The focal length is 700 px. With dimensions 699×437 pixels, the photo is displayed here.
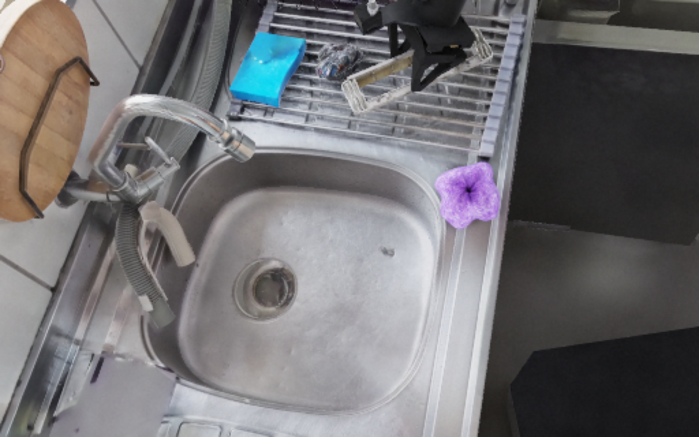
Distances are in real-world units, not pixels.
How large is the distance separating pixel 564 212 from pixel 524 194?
4.33 inches

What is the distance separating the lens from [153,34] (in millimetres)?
1003

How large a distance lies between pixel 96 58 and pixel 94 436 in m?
0.464

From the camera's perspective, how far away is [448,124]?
93.0 centimetres

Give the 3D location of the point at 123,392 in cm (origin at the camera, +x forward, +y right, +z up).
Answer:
(84.7, -27.4, -21.1)

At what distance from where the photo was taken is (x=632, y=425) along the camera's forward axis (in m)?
1.341

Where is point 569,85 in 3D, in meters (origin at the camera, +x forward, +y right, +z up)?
(1.164, 0.367, 0.222)

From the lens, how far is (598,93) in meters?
1.166

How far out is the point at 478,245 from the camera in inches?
33.40

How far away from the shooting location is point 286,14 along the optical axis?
1.047 m

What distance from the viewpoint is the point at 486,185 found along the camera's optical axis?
33.99 inches

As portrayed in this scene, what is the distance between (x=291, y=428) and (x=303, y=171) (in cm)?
36.3

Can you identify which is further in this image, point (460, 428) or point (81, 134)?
point (81, 134)

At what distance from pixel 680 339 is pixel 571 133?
1.579 feet

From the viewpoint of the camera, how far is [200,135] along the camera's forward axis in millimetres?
991

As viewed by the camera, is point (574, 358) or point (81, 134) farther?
point (574, 358)

